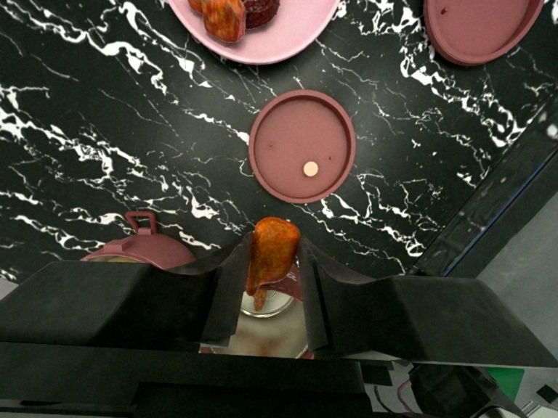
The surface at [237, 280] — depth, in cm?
10.0 centimetres
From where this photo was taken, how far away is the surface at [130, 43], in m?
0.203 metres
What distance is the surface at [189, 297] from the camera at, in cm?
5.1 centimetres
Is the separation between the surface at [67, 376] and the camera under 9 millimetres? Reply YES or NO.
NO
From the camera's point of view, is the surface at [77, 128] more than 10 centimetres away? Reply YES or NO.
YES
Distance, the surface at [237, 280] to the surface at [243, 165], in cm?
18.0 centimetres
